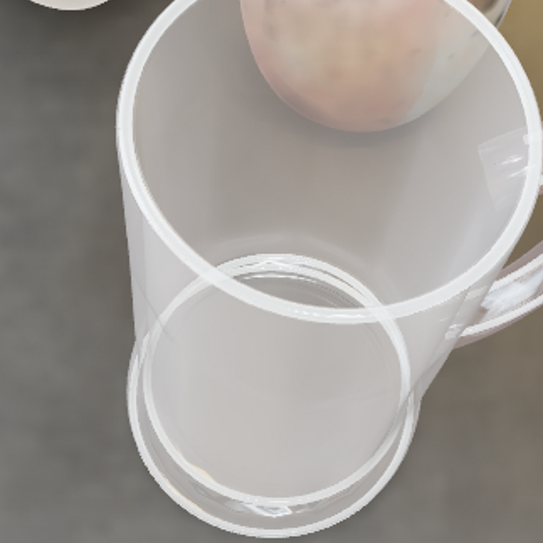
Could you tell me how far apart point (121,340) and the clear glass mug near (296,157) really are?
~9.8 centimeters.
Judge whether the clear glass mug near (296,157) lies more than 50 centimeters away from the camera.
No.
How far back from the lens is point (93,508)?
~32.9 centimeters.
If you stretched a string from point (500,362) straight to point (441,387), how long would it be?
~2.4 centimeters.
